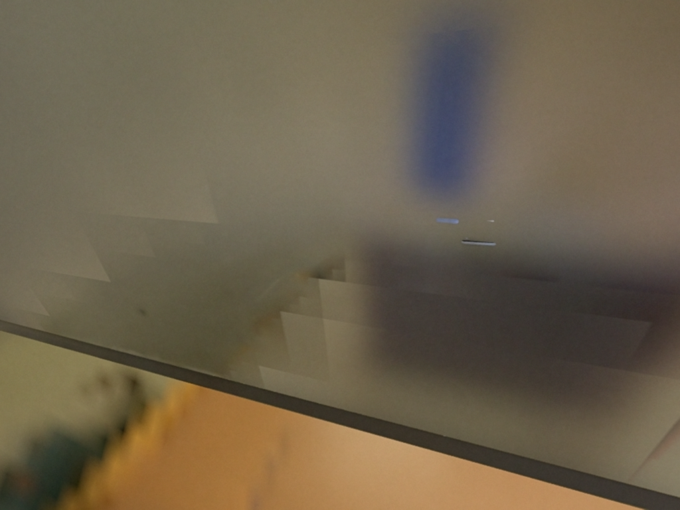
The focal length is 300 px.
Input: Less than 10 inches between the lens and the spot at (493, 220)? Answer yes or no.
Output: No
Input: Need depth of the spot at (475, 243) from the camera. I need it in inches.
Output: 22.3
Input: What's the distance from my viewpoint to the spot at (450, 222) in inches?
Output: 22.2
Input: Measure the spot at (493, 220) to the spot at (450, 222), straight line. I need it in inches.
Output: 2.8
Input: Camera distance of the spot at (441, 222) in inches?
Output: 22.4
